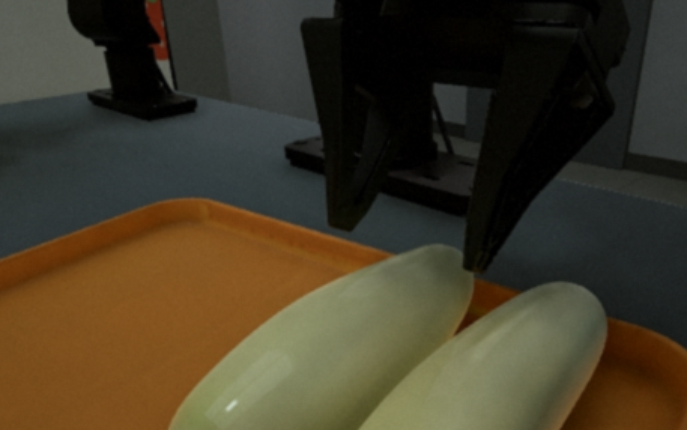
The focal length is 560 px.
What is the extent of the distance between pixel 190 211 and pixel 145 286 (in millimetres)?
85

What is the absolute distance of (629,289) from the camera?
10.77 inches

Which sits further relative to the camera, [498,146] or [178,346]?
[178,346]

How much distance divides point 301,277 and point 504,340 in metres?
0.148

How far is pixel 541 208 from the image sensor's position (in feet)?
1.227

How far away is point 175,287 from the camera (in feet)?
0.957

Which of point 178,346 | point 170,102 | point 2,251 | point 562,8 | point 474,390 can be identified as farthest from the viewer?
point 170,102

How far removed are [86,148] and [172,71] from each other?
0.509m

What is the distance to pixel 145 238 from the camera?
35.3 centimetres

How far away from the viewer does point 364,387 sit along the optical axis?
0.520ft

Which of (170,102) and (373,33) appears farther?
(170,102)

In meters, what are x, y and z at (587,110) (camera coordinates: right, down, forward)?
(0.087, -0.037, 0.203)

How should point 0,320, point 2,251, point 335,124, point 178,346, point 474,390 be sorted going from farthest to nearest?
point 2,251 > point 0,320 > point 178,346 > point 335,124 > point 474,390

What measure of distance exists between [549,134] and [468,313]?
8.7 centimetres

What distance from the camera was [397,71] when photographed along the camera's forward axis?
9.67 inches

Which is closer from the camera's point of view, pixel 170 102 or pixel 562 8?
pixel 562 8

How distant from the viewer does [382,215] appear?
0.377 meters

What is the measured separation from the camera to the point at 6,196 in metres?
0.456

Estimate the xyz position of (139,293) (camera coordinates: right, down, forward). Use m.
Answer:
(-0.105, 0.041, 0.288)

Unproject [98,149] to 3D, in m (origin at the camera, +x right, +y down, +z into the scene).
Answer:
(-0.248, -0.066, 0.578)

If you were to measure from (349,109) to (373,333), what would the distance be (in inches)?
3.66

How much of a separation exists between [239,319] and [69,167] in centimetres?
34.4

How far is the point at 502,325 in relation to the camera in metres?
0.172
